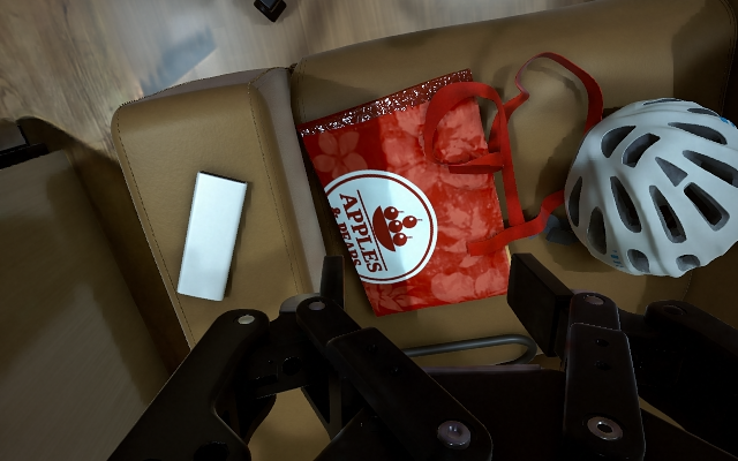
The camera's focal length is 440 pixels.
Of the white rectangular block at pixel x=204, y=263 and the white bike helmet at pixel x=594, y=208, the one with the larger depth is the white bike helmet.
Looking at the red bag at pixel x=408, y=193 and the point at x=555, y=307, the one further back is the red bag at pixel x=408, y=193.
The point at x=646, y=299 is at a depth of 68.6 cm.
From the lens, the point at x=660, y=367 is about 11.9 cm away.
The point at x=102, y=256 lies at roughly 97.8 cm from the camera.
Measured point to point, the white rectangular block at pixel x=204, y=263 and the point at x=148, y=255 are 82.7 cm apart.
